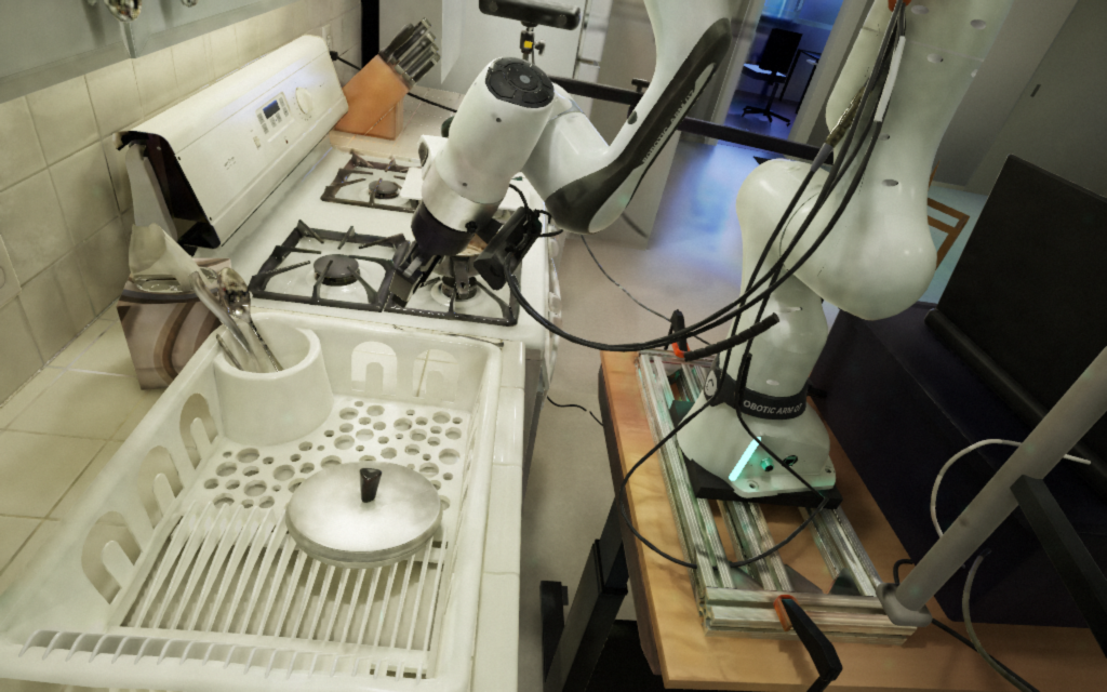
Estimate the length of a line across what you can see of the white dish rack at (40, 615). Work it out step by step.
True span ≈ 34.2 cm
Opposite edges: (86, 489), (484, 531)
Apparent span = sqrt((484 - 86)^2 + (531 - 489)^2) = 400 px
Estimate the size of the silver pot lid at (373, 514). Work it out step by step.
True span ≈ 15.3 cm
Opposite edges: (285, 514), (442, 514)
Apparent span = 442 - 285 = 157 px
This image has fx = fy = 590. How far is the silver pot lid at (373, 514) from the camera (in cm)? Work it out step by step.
Depth = focal length * true span / apparent span = 590 * 15.3 / 157 = 57.5 cm
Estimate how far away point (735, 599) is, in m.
0.668
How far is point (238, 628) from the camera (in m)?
0.549
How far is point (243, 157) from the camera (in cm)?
98.2
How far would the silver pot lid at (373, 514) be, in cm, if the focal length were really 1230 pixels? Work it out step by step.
Depth = focal length * true span / apparent span = 1230 * 15.3 / 157 = 119.9 cm
